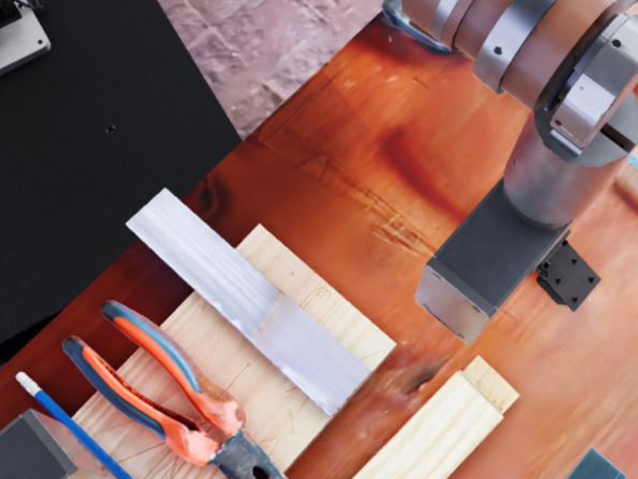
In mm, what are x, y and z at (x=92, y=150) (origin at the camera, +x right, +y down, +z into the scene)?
(-286, -112, 1322)

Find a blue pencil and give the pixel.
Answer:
(36,393)

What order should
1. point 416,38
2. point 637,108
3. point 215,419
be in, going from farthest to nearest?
point 416,38
point 215,419
point 637,108

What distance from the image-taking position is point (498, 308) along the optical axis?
0.54m

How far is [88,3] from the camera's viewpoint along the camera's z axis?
1.38 m

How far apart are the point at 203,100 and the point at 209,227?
56.6cm

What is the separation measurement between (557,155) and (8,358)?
1.03 metres

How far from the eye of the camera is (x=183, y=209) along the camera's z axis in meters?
0.81

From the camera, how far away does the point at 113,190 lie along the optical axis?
1.31m

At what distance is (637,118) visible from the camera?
455mm

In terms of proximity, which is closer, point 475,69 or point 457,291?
point 475,69

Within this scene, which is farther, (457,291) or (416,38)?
(416,38)

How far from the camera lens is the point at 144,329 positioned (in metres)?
0.77

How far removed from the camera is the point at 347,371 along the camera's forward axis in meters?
0.77

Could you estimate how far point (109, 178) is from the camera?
131.1 centimetres

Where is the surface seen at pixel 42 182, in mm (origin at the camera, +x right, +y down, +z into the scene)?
(-345, -71, 1310)

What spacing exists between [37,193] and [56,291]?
0.13 meters

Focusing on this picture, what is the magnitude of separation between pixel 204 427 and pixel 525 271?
0.32m
